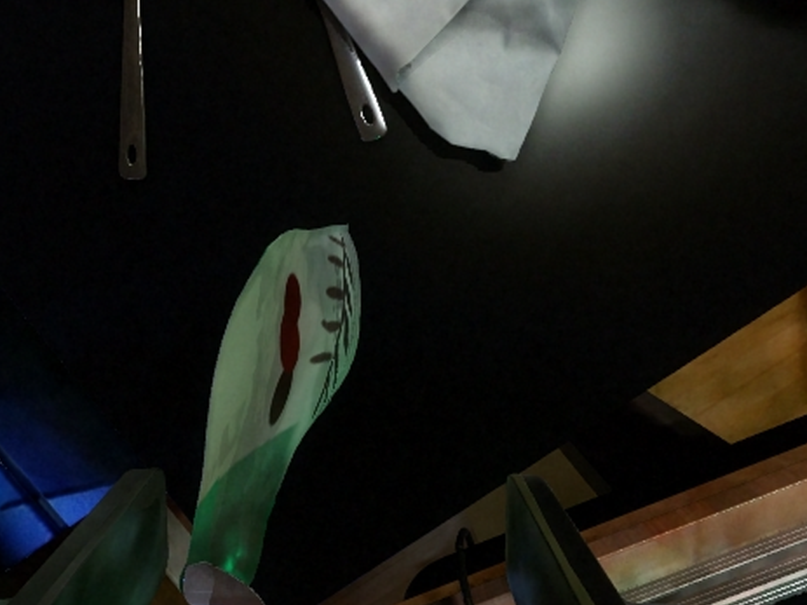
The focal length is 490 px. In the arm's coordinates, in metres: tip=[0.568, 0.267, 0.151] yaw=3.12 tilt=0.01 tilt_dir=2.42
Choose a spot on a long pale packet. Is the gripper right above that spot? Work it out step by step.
Long pale packet: pixel (279, 318)
Spot straight below the gripper: (354, 308)
Gap right in the image ≈ -0.028 m
Gap up in the image ≈ 0.016 m (measured parallel to the ground, though from here the point appears below the landing spot)
Image right, in the arm's axes = (cos(yaw), sin(yaw)) = (cos(3.12), sin(3.12)) = (-1.000, 0.022)
Image up, in the arm's axes = (-sin(yaw), cos(yaw)) = (-0.022, -1.000)
Move = gap right × image right + gap up × image up = -0.028 × (-1.000, 0.022) + 0.016 × (-0.022, -1.000) = (0.028, -0.017) m
New position = tip + move = (0.568, 0.267) + (0.028, -0.017) = (0.596, 0.250) m
Distance to move = √(0.028² + (-0.017)²) = 0.033 m
Lined up (within 0.02 m)? 0.033 ≥ 0.02, so no
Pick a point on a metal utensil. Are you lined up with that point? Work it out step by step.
Metal utensil: pixel (359, 79)
Spot straight below the gripper: (354, 308)
Gap right in the image ≈ 0.002 m
Gap up in the image ≈ 0.144 m
Image right, in the arm's axes = (cos(yaw), sin(yaw)) = (cos(3.12), sin(3.12)) = (-1.000, 0.022)
Image up, in the arm's axes = (-sin(yaw), cos(yaw)) = (-0.022, -1.000)
Move = gap right × image right + gap up × image up = 0.002 × (-1.000, 0.022) + 0.144 × (-0.022, -1.000) = (-0.005, -0.144) m
New position = tip + move = (0.568, 0.267) + (-0.005, -0.144) = (0.563, 0.123) m
Distance to move = √((-0.005)² + (-0.144)²) = 0.144 m
Lined up (within 0.02 m)? 0.144 ≥ 0.02, so no
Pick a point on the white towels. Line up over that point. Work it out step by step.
White towels: pixel (447, 42)
Spot straight below the gripper: (354, 308)
Gap right in the image ≈ 0.058 m
Gap up in the image ≈ 0.165 m
Image right, in the arm's axes = (cos(yaw), sin(yaw)) = (cos(3.12), sin(3.12)) = (-1.000, 0.022)
Image up, in the arm's axes = (-sin(yaw), cos(yaw)) = (-0.022, -1.000)
Move = gap right × image right + gap up × image up = 0.058 × (-1.000, 0.022) + 0.165 × (-0.022, -1.000) = (-0.062, -0.164) m
New position = tip + move = (0.568, 0.267) + (-0.062, -0.164) = (0.506, 0.103) m
Distance to move = √((-0.062)² + (-0.164)²) = 0.175 m
Lined up before the move (within 0.02 m)? 0.175 ≥ 0.02, so no
